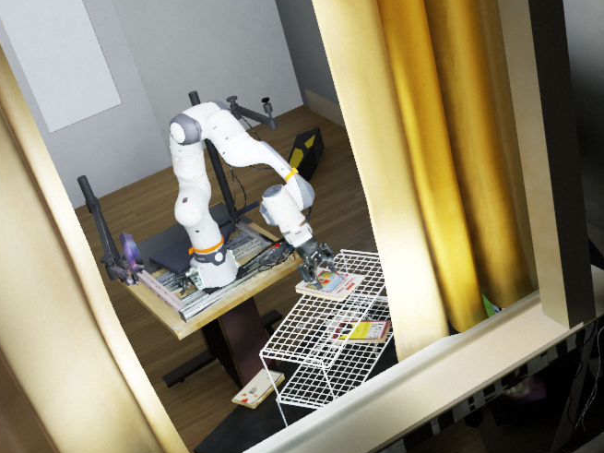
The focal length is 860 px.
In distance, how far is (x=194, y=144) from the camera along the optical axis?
9.503 feet

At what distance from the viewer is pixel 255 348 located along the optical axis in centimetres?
342.3

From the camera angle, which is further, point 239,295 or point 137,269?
point 239,295

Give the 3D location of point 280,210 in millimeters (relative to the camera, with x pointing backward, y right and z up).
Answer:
(-2638, -65, 48)

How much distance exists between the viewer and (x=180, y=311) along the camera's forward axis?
10.084ft

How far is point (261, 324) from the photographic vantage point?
11.140ft

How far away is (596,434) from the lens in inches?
122.50

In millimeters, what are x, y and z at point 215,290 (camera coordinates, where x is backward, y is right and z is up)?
(-3141, -316, -232)

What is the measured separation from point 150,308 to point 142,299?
0.090 metres

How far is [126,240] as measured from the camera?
8.494ft

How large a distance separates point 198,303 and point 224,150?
2.102ft

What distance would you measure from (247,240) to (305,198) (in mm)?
786

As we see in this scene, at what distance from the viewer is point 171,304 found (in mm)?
3134

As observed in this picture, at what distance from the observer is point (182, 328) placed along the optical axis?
3044 millimetres

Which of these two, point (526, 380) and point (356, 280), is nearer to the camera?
point (356, 280)

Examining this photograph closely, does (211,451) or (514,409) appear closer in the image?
(211,451)

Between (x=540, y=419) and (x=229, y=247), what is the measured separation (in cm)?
136.9
